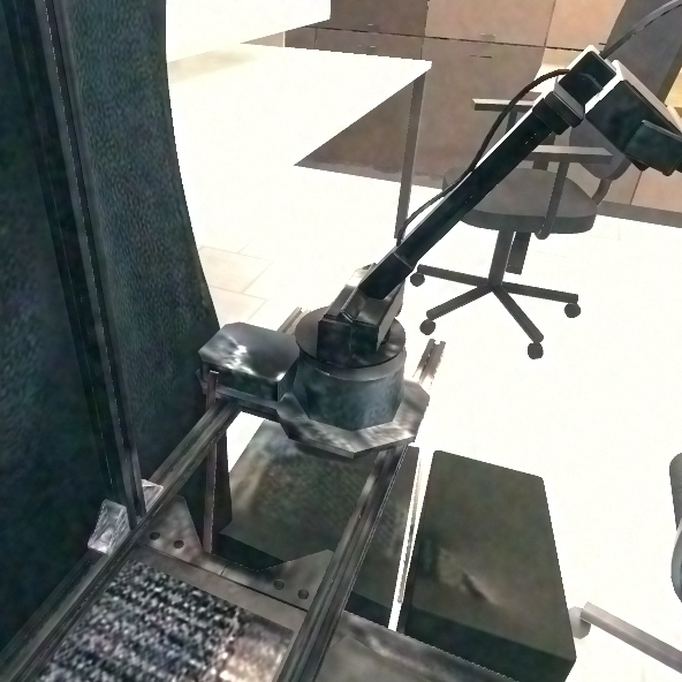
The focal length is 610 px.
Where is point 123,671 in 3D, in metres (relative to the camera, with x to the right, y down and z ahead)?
(-0.145, 0.219, 0.395)

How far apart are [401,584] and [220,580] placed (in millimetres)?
363

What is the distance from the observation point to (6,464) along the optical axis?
1.350 feet

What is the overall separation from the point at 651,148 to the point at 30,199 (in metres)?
0.375

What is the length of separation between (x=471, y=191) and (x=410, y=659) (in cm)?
33.9

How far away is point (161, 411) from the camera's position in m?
0.600

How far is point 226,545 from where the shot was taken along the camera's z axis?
81.3cm

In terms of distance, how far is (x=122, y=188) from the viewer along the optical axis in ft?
1.818

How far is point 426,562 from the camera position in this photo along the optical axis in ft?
2.635

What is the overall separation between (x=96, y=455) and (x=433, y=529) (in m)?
0.515

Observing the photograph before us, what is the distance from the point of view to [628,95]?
14.87 inches

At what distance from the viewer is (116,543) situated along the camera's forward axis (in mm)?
451

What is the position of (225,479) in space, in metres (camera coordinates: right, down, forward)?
(-0.152, 0.178, 0.775)

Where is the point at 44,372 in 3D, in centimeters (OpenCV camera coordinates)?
(-20.8, 2.2, 41.2)

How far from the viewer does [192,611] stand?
1.429ft

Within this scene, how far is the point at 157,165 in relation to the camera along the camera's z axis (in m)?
0.592
